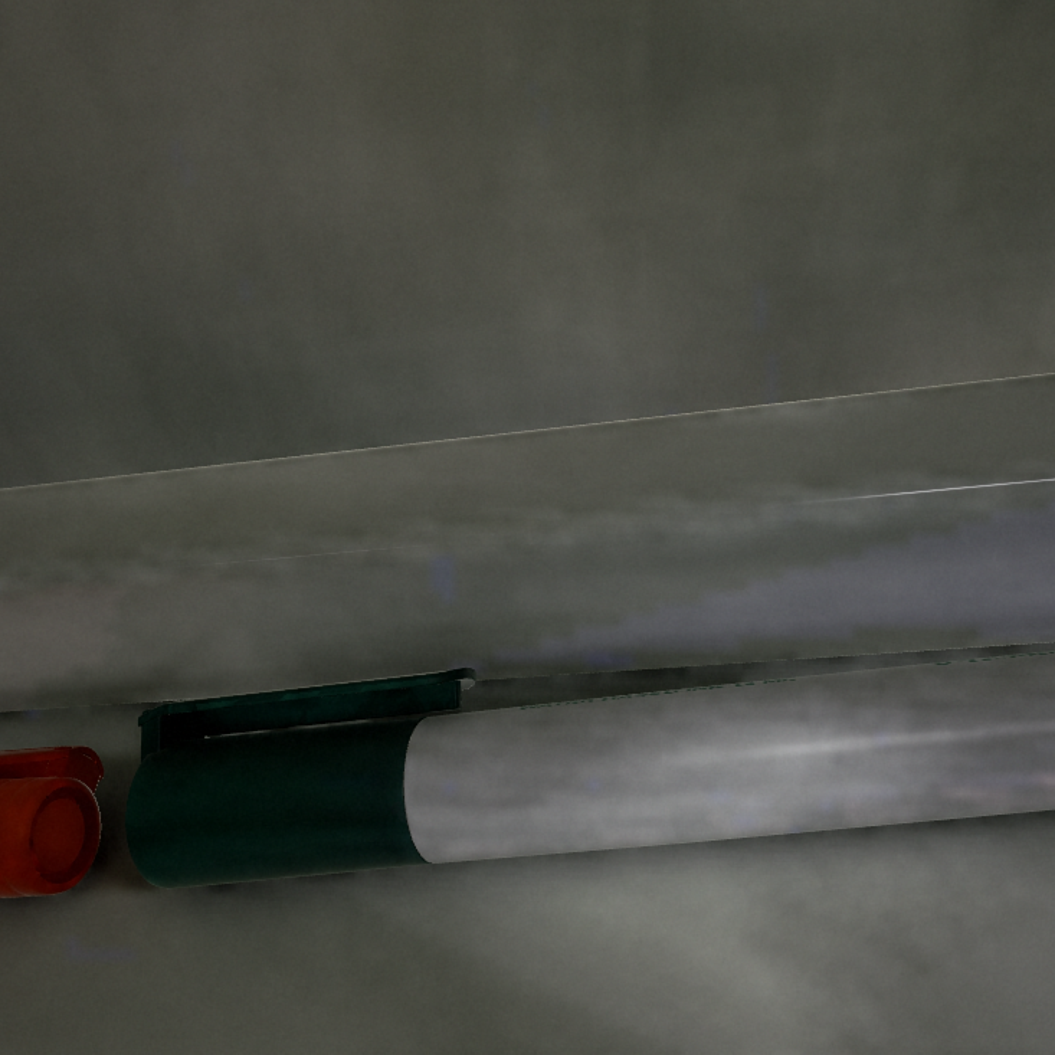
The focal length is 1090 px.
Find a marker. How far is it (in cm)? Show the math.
Location: (871, 731)
Endpoints: (898, 666), (912, 822)
Span in the image = √((912 - 898)² + (822 - 666)²) = 157 px
Real span ≈ 1.7 cm
Distance = focal length × real span / span in the image = 1090 × 1.7 / 157 = 11.8 cm
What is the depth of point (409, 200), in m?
0.433
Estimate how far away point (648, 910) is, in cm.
12.2
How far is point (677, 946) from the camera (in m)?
0.118
